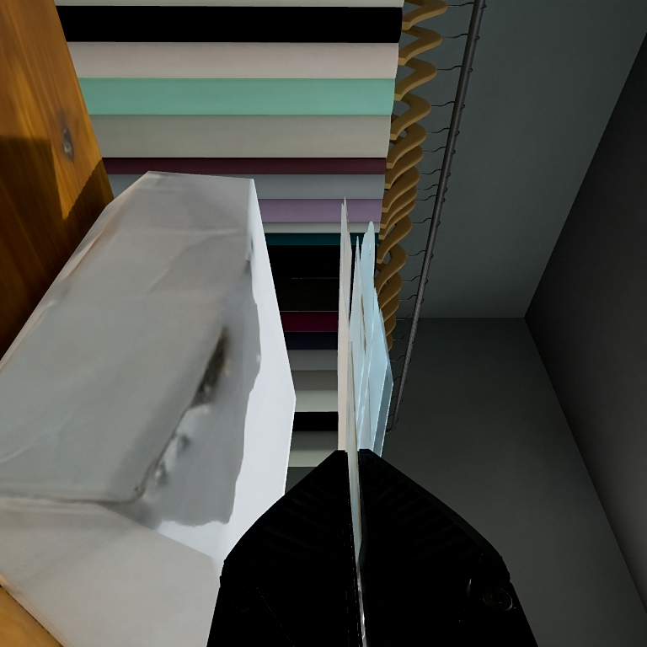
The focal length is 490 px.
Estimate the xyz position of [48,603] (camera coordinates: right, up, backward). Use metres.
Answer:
(-0.162, -0.165, -0.288)

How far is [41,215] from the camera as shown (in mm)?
312

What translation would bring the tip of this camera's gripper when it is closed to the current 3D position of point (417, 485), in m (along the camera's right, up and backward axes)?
(0.014, 0.008, 0.018)

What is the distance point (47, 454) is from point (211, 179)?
9.56 inches

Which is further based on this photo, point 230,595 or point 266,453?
point 266,453

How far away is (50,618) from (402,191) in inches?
45.09

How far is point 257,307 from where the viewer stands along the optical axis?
0.34m

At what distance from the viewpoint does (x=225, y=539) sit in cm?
26.6

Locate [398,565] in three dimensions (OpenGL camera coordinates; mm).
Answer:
(14, -45, -91)

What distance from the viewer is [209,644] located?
0.08 meters

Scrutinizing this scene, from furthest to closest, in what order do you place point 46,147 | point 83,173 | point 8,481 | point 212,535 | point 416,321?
point 416,321
point 83,173
point 46,147
point 212,535
point 8,481

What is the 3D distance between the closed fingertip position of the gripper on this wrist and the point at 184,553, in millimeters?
161

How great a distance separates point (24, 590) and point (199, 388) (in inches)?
5.99

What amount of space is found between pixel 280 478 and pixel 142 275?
26.9 centimetres

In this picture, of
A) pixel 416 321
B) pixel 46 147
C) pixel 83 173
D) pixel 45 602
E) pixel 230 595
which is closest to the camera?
pixel 230 595

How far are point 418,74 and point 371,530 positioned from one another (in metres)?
1.18

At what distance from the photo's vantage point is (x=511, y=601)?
0.08m

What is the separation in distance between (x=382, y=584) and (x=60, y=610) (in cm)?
29.6

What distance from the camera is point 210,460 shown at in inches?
10.39

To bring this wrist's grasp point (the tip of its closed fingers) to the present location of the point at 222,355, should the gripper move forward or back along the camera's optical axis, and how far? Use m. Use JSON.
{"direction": "forward", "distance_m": 0.151}

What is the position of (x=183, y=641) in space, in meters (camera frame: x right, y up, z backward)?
(-0.097, -0.221, -0.339)

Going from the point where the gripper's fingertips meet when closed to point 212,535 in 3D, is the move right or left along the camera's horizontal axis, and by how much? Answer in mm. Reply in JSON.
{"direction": "left", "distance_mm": 66}

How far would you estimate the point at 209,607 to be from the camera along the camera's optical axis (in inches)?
11.90

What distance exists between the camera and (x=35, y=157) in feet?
1.00

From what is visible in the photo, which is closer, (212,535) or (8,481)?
(8,481)

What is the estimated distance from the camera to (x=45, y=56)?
12.47 inches

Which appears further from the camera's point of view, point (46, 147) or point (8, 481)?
point (46, 147)
